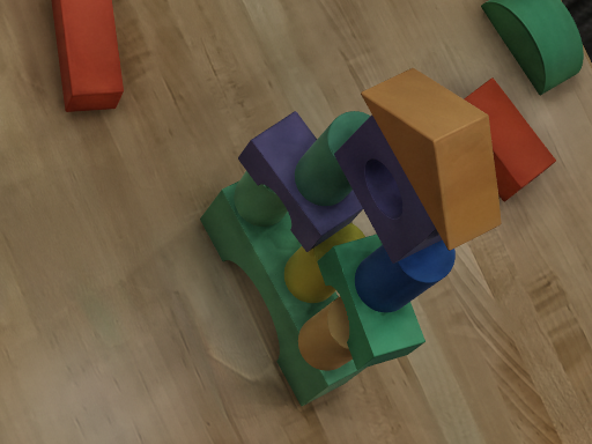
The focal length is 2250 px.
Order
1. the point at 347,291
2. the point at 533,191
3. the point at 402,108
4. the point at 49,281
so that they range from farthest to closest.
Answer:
the point at 533,191, the point at 49,281, the point at 347,291, the point at 402,108

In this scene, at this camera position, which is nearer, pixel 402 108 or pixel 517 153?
pixel 402 108

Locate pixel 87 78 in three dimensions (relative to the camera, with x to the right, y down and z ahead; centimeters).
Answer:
(-14.4, -9.9, 155.1)

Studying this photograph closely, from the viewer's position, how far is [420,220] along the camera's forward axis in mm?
1271

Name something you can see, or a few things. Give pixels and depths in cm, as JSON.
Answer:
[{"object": "purple arch block", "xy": [266, 149], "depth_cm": 140.7}, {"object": "green half round block", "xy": [524, 23], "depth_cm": 164.1}, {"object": "triangular block", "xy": [446, 146], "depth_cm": 122.0}, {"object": "green small arch block", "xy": [386, 337], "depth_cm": 139.3}]

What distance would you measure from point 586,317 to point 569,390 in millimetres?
57

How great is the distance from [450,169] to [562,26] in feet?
1.48

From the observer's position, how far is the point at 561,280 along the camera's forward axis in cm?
163.9

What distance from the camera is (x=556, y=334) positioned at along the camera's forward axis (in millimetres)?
1627

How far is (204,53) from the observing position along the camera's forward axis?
5.306 feet

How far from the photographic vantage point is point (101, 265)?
155.7 cm

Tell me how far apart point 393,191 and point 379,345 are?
119 mm

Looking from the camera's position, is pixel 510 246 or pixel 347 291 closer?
pixel 347 291

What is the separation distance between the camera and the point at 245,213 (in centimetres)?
149.9

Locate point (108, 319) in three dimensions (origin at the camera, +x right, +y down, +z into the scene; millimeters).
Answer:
(-129, 67, 1548)

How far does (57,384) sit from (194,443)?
0.10 meters

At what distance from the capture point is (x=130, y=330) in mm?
1550

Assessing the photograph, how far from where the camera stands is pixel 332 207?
1.41 meters
